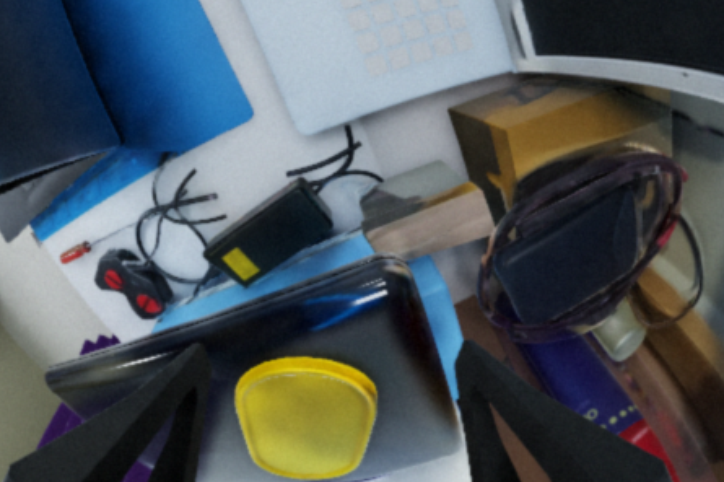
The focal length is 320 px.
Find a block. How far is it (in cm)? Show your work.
Pixel: (441, 220)
Endpoints: (419, 200), (436, 252)
Span in pixels = sqrt((436 - 419)^2 + (252 - 200)^2) = 55 px
True span ≈ 3.8 cm
Depth = focal length * true span / span in pixels = 320 * 3.8 / 55 = 22.1 cm
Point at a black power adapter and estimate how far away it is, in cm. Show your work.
Pixel: (296, 227)
Endpoints: (251, 210), (285, 260)
Span in pixels = sqrt((285 - 251)^2 + (260 - 210)^2) = 60 px
True span ≈ 5.2 cm
Depth = focal length * true span / span in pixels = 320 * 5.2 / 60 = 27.7 cm
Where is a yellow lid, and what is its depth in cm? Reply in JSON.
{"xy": [305, 435], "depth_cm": 19.1}
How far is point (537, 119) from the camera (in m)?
0.161
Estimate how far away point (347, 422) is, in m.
0.183
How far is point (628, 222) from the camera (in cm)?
17.6
